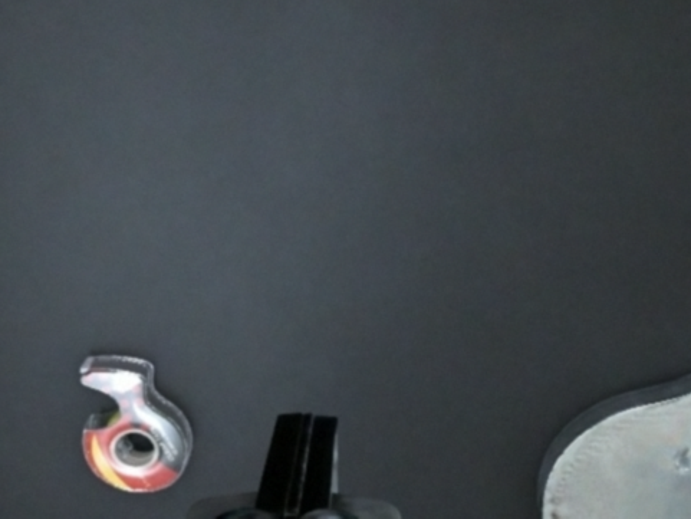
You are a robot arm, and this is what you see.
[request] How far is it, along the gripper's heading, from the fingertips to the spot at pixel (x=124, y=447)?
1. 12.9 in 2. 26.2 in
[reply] 1
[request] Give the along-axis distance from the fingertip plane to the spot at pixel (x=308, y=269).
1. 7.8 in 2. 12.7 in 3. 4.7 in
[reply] 2
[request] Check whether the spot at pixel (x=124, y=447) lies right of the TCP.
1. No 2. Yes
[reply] 1
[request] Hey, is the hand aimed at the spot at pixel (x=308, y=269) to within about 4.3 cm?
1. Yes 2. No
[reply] 2
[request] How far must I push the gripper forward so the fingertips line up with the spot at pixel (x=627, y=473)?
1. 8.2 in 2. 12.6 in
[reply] 2
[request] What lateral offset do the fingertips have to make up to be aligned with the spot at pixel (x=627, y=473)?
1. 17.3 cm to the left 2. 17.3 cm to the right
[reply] 2
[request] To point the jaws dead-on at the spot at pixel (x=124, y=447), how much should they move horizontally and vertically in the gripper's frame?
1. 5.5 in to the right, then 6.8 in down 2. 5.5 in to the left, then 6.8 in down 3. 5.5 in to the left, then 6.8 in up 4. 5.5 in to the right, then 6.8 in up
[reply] 2
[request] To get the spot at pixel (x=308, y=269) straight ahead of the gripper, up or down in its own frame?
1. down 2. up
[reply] 1
